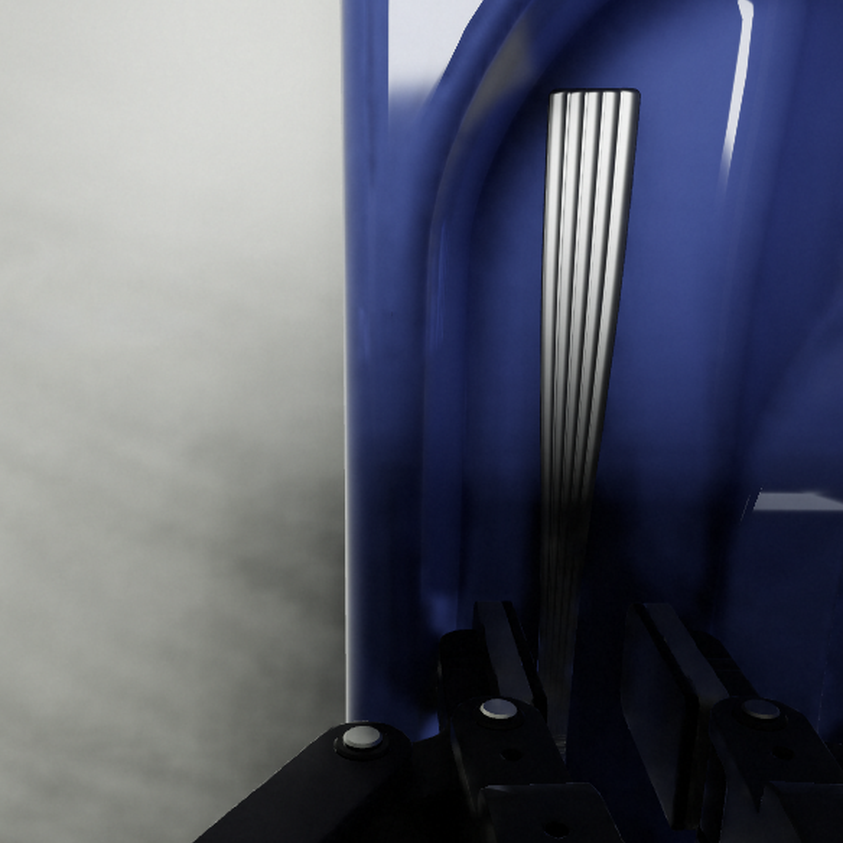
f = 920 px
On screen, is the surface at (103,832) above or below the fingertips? below
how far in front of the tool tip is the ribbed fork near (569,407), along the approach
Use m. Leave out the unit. 0.008
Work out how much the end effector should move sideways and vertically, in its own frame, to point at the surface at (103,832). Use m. left 0.097; down 0.058
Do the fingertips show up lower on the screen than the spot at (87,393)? yes
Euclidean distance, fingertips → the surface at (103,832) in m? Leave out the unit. 0.116
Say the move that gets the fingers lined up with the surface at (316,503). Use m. left 0.046; up 0.022
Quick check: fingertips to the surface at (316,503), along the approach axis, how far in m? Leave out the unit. 0.019
